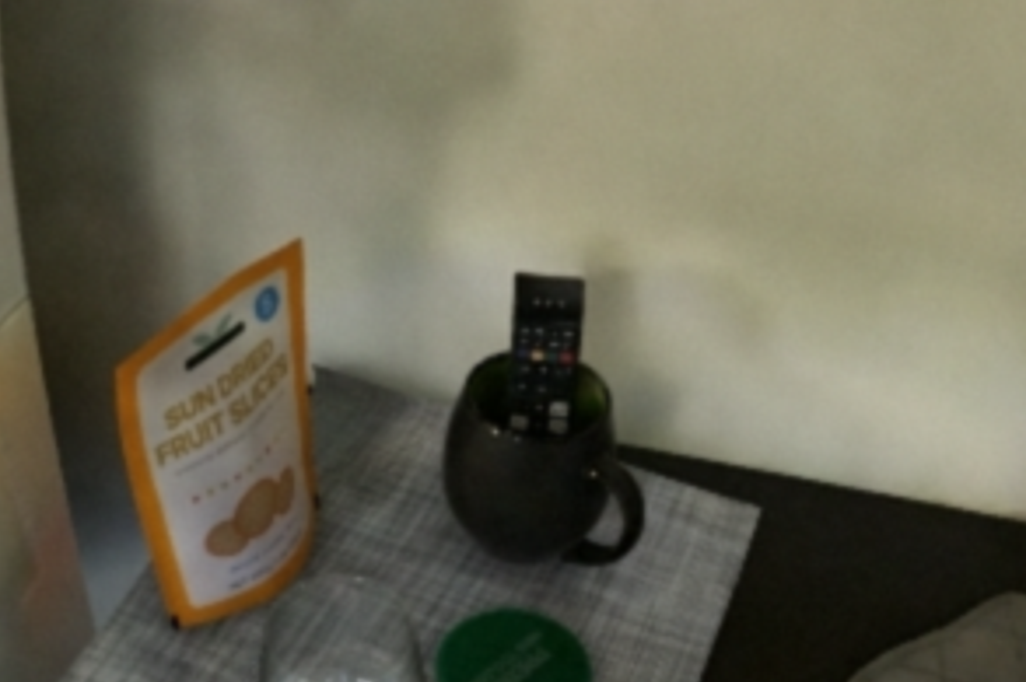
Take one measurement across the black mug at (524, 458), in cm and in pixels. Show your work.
Real size ≈ 10.2 cm
Opposite edges: (441, 458), (615, 458)
Size in pixels = 615 - 441 = 174 px
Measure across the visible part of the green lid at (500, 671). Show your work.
Real size ≈ 8.8 cm
Opposite edges: (434, 671), (591, 671)
Size in pixels = 591 - 434 = 157 px
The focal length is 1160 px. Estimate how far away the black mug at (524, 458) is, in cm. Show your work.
Depth = focal length × real size / size in pixels = 1160 × 10.2 / 174 = 68.0 cm
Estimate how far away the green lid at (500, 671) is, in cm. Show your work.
Depth = focal length × real size / size in pixels = 1160 × 8.8 / 157 = 65.0 cm
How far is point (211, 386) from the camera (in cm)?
56.5
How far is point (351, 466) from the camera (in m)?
0.748
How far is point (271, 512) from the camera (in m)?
0.627
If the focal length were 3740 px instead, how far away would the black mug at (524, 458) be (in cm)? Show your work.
Depth = focal length × real size / size in pixels = 3740 × 10.2 / 174 = 219.2 cm
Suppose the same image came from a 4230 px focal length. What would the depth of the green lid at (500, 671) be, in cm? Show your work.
Depth = focal length × real size / size in pixels = 4230 × 8.8 / 157 = 237.1 cm
